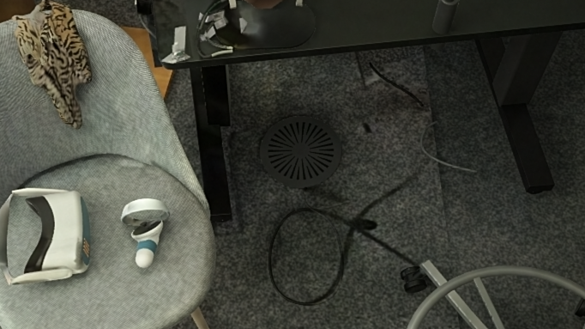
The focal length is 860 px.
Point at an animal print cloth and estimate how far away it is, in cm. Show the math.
Location: (48, 46)
Edge pixels: (35, 6), (81, 125)
Apparent size = √((81 − 35)² + (125 − 6)²) = 128 px
Physical size ≈ 26.4 cm
Distance = focal length × physical size / apparent size = 860 × 26.4 / 128 = 177.4 cm
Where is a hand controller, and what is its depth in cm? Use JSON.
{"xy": [143, 236], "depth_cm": 169.5}
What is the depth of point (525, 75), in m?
2.186
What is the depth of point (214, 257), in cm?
173.6
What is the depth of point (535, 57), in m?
2.121
